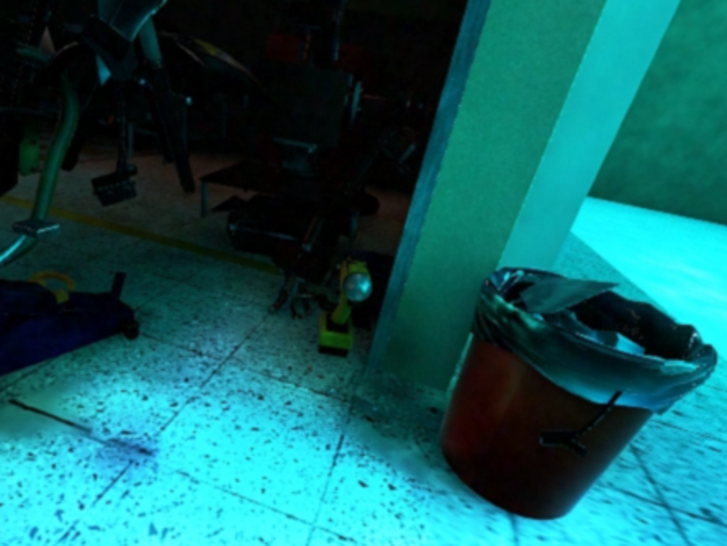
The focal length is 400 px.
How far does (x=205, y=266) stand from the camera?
1.320m

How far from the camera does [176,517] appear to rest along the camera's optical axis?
50.8cm

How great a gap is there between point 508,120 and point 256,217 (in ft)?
3.270

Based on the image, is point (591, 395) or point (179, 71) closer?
point (591, 395)

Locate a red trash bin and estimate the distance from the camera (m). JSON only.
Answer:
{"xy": [572, 368], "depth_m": 0.559}

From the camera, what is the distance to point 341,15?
1525 millimetres

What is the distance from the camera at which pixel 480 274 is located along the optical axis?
2.863 ft

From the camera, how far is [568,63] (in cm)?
74.5

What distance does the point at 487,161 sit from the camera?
31.90 inches

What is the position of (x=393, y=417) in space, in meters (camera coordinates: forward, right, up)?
(0.836, 0.056, -0.309)

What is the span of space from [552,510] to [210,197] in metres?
2.050

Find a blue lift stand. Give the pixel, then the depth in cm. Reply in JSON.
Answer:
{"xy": [17, 312], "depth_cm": 65.8}

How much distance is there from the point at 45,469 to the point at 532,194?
1074 millimetres

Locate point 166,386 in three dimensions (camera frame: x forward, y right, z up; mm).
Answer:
(745, -405, -231)

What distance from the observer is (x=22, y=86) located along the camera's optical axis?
2.095 ft

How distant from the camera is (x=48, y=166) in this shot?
2.255 ft

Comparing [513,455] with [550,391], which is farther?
[513,455]

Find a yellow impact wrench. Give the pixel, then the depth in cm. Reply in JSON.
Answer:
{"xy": [359, 286], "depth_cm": 88.5}

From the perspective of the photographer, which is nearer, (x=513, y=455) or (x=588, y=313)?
(x=513, y=455)

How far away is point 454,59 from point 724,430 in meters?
1.123
